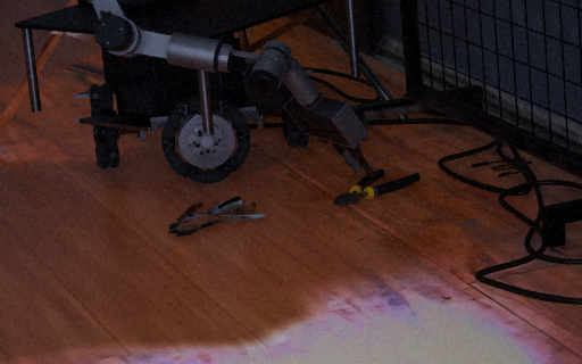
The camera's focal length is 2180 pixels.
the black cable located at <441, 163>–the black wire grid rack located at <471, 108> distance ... 0.5 feet
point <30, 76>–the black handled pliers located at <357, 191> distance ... 2.4 feet
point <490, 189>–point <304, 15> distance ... 2.7 feet
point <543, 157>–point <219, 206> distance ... 2.0 feet
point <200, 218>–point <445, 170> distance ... 1.7 feet
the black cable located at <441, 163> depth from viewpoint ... 14.0 feet
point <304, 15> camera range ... 15.5 feet
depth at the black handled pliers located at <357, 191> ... 13.6 feet
